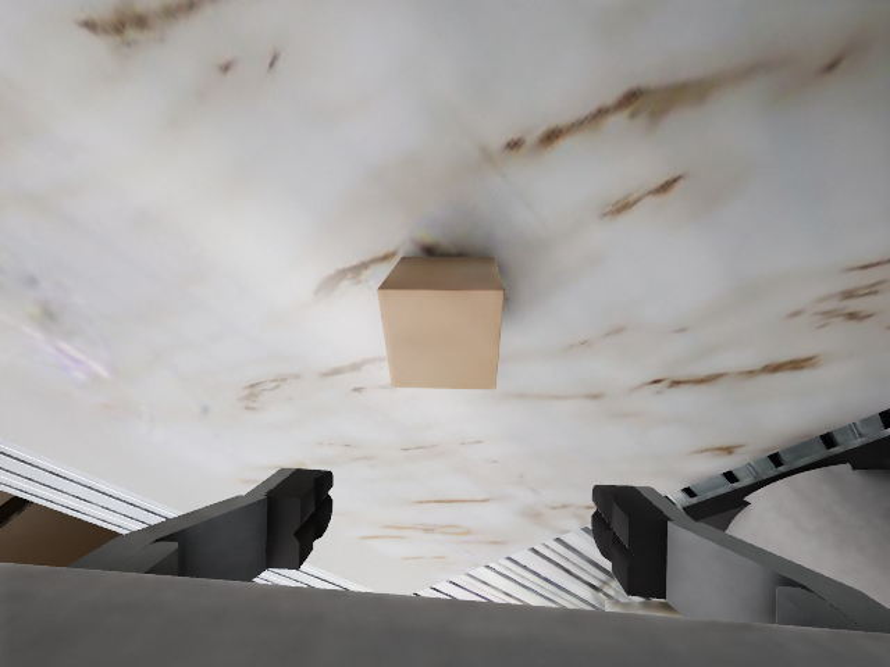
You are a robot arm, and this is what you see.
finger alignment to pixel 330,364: 10.7 centimeters left, 2.4 centimeters up
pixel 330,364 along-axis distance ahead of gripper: 13.7 centimeters
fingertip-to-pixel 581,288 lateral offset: 8.1 centimeters right
